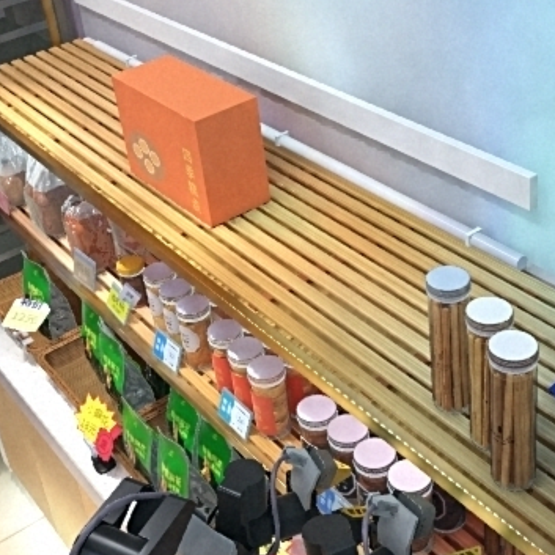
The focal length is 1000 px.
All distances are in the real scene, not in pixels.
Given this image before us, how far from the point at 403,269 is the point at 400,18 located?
0.417 m

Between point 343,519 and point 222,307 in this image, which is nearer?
point 343,519

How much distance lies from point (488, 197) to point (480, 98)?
0.578 feet

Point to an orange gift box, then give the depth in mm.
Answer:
(178, 150), 1785 mm

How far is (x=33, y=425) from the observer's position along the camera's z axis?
2622 mm

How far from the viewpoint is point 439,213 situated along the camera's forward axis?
1.725 m

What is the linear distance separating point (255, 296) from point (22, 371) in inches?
49.14

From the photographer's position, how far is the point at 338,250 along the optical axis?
5.579ft

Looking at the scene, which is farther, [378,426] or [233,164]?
[233,164]

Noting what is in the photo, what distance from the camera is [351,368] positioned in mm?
1447

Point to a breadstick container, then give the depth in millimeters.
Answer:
[508, 447], 1189 millimeters

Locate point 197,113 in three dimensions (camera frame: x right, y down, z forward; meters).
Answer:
(-0.139, -0.283, 1.708)

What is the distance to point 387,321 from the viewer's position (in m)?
1.527

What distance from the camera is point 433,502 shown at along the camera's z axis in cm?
158.3

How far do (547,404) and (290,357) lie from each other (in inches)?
15.12

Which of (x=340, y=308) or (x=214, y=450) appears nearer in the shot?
(x=340, y=308)

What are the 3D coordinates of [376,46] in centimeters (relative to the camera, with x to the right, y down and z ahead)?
(17.3, -40.3, 171.6)

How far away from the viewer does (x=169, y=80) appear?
1845mm

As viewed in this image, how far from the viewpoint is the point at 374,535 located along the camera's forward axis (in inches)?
49.90
